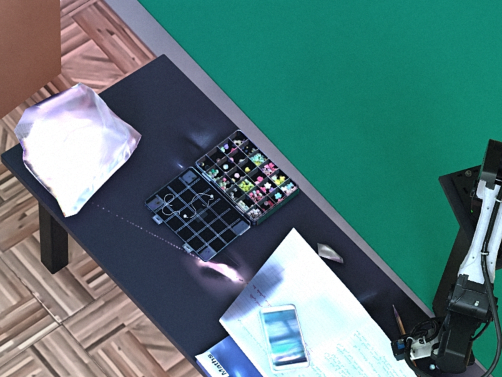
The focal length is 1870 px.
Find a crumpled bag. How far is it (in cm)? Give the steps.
Pixel: (70, 134)
Opposite edges: (30, 107), (107, 179)
Span in the image = √((107 − 30)² + (179 − 107)²) = 105 px
Real span ≈ 20.4 cm
Distance = focal length × real span / span in the image = 1870 × 20.4 / 105 = 363.3 cm
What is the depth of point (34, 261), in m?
4.03
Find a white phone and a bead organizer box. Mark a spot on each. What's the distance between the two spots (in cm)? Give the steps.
White phone: at (279, 344), depth ≈ 346.5 cm
Bead organizer box: at (213, 219), depth ≈ 362.9 cm
Offset across the image ≈ 26.5 cm
Depth offset = 362.9 − 346.5 = 16.4 cm
Total distance = √(offset across the image² + depth offset²) = √(26.5² + 16.4²) = 31.2 cm
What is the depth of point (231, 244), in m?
3.61
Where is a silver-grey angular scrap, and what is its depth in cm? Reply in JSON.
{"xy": [330, 254], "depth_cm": 360.6}
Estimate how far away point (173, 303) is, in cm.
353.3
